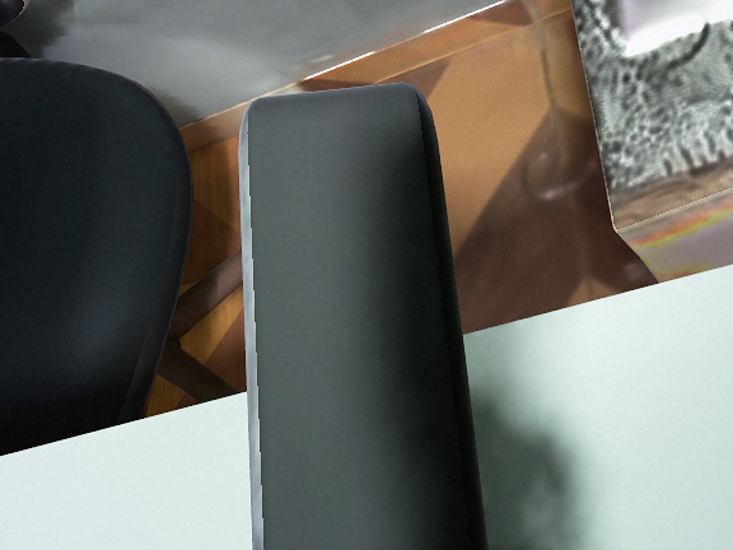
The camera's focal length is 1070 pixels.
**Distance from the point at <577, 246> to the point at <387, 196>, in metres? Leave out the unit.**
1.09

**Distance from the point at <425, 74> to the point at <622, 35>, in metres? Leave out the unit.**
0.61

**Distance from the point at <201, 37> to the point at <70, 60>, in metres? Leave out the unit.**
0.16

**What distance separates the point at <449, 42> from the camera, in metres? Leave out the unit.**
1.37

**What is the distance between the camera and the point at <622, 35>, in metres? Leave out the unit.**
0.81

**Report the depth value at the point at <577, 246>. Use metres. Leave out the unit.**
1.24

